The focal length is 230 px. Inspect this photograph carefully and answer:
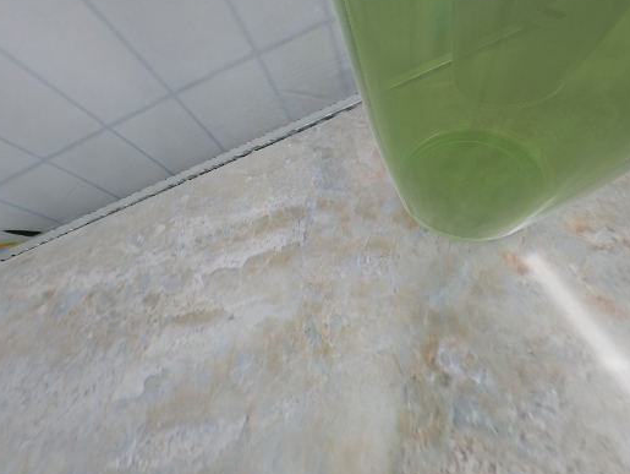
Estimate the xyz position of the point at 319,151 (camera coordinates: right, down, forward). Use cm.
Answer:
(0.5, -5.6, 14.3)

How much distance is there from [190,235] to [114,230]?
0.07 meters

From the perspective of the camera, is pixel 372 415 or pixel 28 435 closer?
pixel 372 415

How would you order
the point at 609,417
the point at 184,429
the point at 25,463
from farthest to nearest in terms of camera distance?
the point at 25,463
the point at 184,429
the point at 609,417

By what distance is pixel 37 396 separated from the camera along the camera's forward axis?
0.481 ft

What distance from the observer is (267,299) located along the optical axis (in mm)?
117

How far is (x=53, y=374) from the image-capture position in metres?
0.15

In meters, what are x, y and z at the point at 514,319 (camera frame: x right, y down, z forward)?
(0.072, 0.029, 0.076)

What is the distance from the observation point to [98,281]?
168 millimetres

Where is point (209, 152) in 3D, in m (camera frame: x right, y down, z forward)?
(-0.110, -0.095, 0.256)

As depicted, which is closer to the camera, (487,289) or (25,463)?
(487,289)

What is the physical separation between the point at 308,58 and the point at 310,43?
11 millimetres

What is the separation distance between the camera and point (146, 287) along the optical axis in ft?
0.49

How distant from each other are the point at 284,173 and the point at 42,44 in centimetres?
18.3

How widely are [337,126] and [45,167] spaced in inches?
11.00

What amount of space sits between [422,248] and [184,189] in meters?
0.17

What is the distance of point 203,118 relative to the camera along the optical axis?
0.22 metres

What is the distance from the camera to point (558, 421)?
0.06 meters

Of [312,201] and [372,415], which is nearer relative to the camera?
[372,415]

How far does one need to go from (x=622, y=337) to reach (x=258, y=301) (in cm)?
13.4

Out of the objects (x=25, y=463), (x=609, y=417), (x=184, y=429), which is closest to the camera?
(x=609, y=417)

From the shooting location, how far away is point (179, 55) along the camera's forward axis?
0.18 m

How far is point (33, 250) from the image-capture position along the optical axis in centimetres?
21.2
